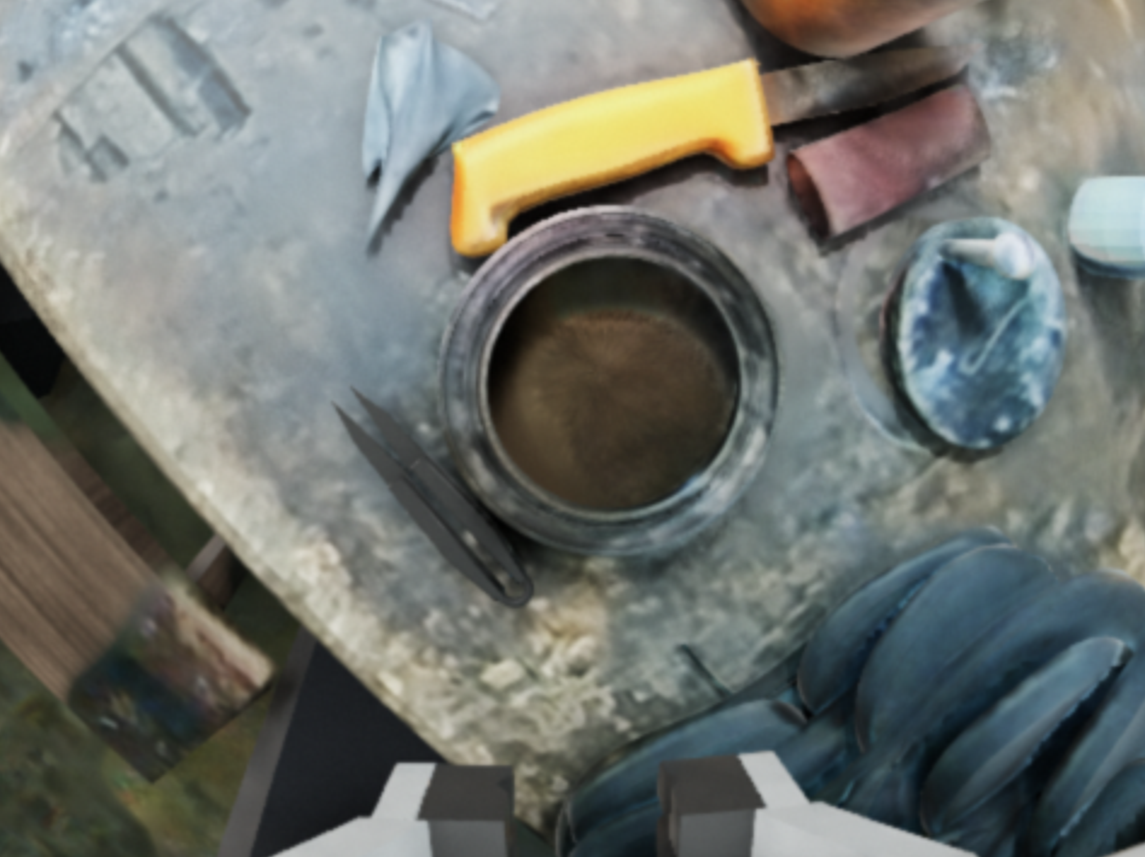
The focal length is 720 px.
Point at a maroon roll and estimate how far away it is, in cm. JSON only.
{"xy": [911, 155], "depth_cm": 22.5}
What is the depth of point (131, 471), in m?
0.880
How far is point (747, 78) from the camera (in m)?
0.211
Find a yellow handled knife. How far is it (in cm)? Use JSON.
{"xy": [566, 158], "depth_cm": 21.3}
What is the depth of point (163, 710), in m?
0.462
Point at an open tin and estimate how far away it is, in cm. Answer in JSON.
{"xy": [571, 358], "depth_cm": 24.5}
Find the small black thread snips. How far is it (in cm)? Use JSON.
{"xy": [438, 534], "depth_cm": 25.8}
